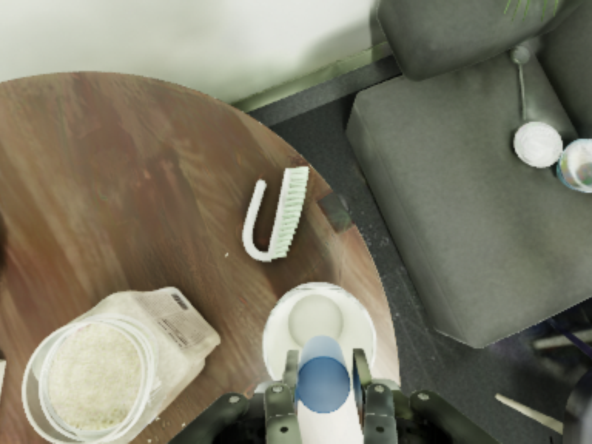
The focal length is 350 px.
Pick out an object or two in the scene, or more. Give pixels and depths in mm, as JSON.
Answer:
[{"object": "open jar", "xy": [63, 386], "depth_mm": 285}, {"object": "small blue cylinder", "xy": [316, 370], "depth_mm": 186}]

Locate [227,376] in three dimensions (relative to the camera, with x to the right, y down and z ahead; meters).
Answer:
(-0.078, 0.177, 0.401)

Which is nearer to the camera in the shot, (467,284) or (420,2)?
(420,2)

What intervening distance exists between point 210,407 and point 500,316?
1.18 meters

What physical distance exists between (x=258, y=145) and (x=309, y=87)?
49.56 inches

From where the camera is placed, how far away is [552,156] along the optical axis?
3.661ft

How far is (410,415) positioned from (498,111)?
130.7 centimetres

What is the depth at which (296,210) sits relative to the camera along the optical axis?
416mm

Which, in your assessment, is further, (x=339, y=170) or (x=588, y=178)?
(x=339, y=170)

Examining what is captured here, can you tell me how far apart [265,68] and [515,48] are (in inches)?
35.49

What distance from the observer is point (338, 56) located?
4.742 feet

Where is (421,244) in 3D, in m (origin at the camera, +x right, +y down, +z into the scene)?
(0.422, 0.075, 1.135)

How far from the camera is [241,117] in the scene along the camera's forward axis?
0.45m

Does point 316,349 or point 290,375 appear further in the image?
point 316,349

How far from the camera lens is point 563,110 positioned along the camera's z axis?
3.820 feet

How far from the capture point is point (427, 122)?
45.95 inches

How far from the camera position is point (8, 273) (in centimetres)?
42.5

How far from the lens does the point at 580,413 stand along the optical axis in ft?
3.17
